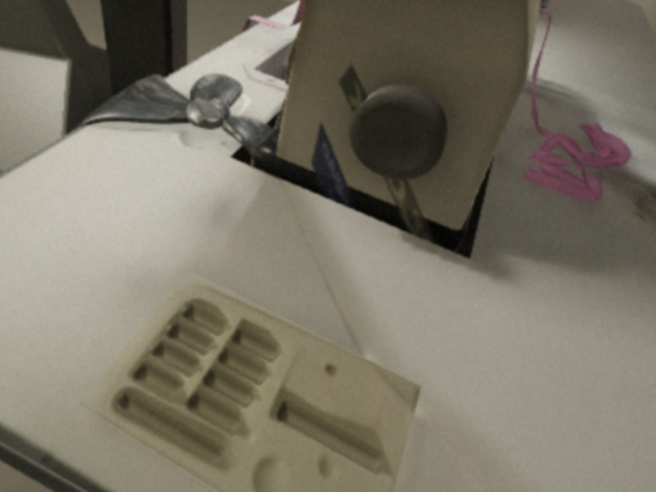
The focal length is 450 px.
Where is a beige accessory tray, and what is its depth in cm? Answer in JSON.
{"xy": [264, 397], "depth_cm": 23.2}
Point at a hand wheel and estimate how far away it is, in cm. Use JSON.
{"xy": [394, 148], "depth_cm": 29.4}
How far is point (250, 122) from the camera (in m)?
0.404
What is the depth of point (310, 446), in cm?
21.8
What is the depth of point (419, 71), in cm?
29.4
